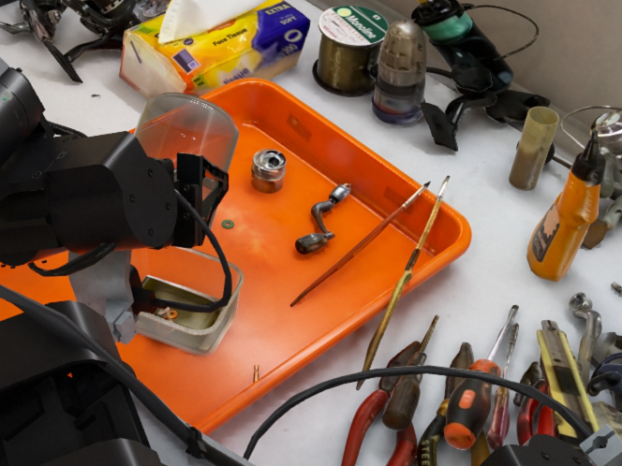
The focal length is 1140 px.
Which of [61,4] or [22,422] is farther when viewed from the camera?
[61,4]

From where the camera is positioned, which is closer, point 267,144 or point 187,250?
point 187,250

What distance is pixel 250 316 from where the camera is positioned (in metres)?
0.963

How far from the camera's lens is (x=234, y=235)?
3.391 feet

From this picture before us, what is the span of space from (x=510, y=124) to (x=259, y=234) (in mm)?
330

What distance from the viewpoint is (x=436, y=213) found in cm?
101.4

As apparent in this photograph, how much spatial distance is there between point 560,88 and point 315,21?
0.288m

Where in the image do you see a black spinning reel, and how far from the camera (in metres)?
[481, 77], 1.142 metres

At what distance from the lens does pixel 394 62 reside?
1.133 meters

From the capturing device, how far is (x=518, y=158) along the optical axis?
110.9 centimetres

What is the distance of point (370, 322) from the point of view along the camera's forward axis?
0.977 meters

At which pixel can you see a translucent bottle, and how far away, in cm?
[394,110], 116.8 cm

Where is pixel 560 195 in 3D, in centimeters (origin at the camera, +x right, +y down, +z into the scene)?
(22.1, -3.4, 102.3)

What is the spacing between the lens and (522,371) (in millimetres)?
956

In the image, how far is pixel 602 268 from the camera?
1058 mm

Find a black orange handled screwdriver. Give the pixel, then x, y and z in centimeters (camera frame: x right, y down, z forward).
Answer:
(466, 406), at (11.8, 13.1, 86.9)

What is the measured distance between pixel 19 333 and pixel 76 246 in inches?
12.67

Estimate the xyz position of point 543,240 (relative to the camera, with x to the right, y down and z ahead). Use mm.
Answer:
(207, 7, 1026)

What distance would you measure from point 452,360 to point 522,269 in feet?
0.467

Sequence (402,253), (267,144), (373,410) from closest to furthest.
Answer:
(373,410) < (402,253) < (267,144)
